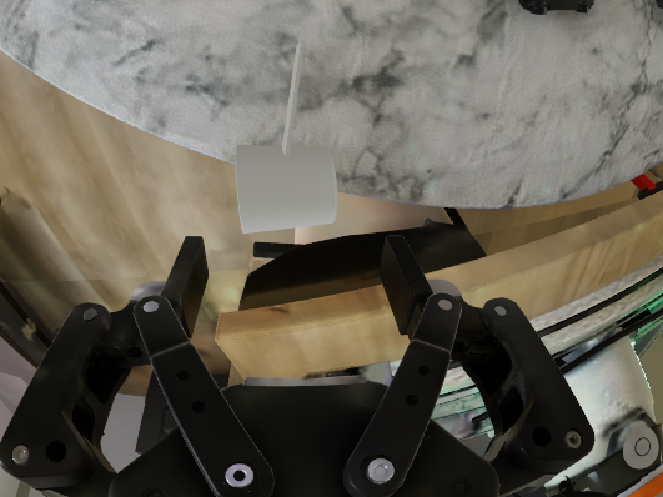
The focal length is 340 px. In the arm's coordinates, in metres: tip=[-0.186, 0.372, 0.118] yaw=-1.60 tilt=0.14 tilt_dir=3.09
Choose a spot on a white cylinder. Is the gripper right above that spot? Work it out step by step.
White cylinder: pixel (266, 181)
Going straight down, the gripper lands at: (293, 202)
Gap right in the image ≈ -0.013 m
Gap up in the image ≈ 0.011 m
Image right, in the arm's axes = (cos(yaw), sin(yaw)) = (cos(-1.60), sin(-1.60)) = (-0.029, -1.000)
Image up, in the arm's axes = (-sin(yaw), cos(yaw)) = (1.000, -0.029)
Move = gap right × image right + gap up × image up = -0.013 × (-0.029, -1.000) + 0.011 × (1.000, -0.029) = (0.011, 0.013) m
New position = tip + move = (-0.186, 0.372) + (0.011, 0.013) = (-0.175, 0.385) m
Length of the move = √(0.011² + 0.013²) = 0.017 m
Lined up (within 0.02 m)? 0.017 < 0.02, so yes
